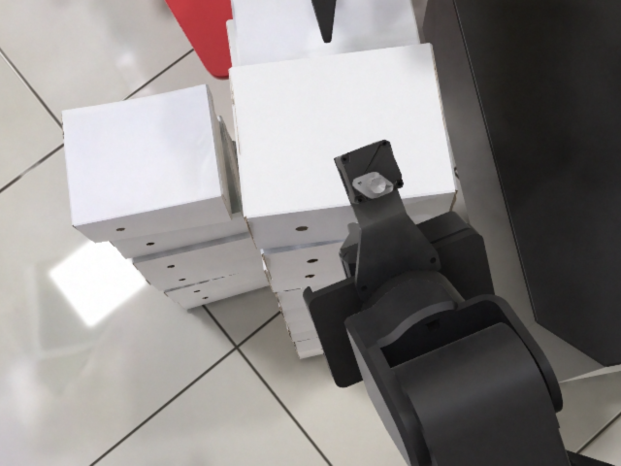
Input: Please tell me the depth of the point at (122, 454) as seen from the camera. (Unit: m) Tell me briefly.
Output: Depth: 1.112 m.
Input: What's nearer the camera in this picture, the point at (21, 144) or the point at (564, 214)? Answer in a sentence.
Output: The point at (564, 214) is nearer.
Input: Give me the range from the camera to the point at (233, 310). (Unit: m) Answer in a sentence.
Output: That's 1.158 m.
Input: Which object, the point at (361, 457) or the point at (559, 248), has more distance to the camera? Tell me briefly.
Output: Probably the point at (361, 457).
